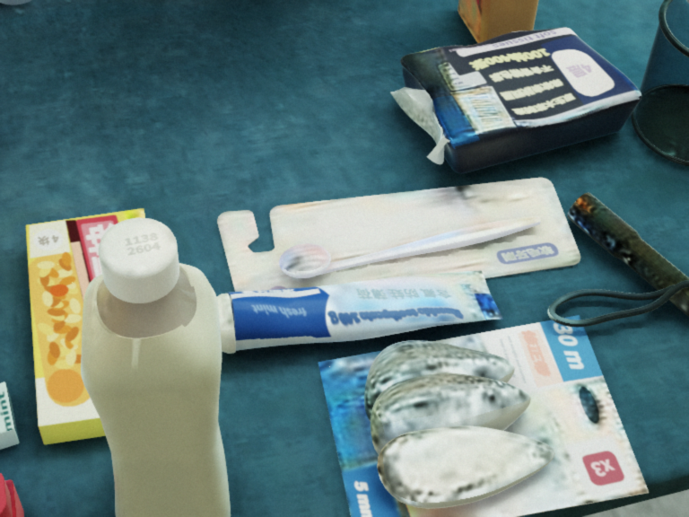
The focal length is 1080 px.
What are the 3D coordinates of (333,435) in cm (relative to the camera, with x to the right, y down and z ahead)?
(-0.7, 10.3, 62.7)

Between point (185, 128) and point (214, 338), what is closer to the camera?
point (214, 338)

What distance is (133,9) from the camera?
2.797ft

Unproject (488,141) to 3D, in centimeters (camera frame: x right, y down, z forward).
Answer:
(9.8, -7.9, 73.0)

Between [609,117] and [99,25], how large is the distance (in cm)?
39.5

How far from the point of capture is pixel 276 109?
2.604ft

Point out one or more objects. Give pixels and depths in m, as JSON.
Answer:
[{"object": "blister pack", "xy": [412, 442], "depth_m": 0.594}, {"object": "dark blue tissue pack", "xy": [520, 116], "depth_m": 0.741}, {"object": "dark flashlight", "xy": [606, 227], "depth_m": 0.714}]

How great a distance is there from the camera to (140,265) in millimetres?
417

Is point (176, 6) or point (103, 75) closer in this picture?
point (103, 75)

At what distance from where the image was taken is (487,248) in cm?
72.1

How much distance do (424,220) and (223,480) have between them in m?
0.258

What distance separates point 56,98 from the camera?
0.785 m

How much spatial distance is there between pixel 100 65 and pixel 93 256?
0.202 meters

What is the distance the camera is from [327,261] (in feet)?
2.260

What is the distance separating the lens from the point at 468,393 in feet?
2.005

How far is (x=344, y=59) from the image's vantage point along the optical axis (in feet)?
2.732

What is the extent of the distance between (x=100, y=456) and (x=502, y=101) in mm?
360

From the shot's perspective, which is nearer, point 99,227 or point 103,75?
point 99,227
